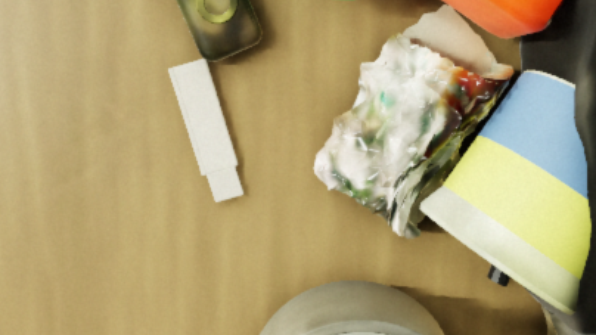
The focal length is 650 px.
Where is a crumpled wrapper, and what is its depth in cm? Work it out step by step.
Pixel: (390, 174)
Opposite edges: (359, 203), (465, 22)
Size in pixels = sqrt((465 - 359)**2 + (203 - 22)**2) = 210 px
Physical size ~ 8.2 cm
Distance from the camera = focal length * physical size / size in pixels = 650 * 8.2 / 210 = 25.4 cm
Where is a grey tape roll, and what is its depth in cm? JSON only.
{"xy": [359, 309], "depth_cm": 24.1}
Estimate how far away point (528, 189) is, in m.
0.211
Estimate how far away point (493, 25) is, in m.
0.234
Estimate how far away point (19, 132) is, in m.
0.261
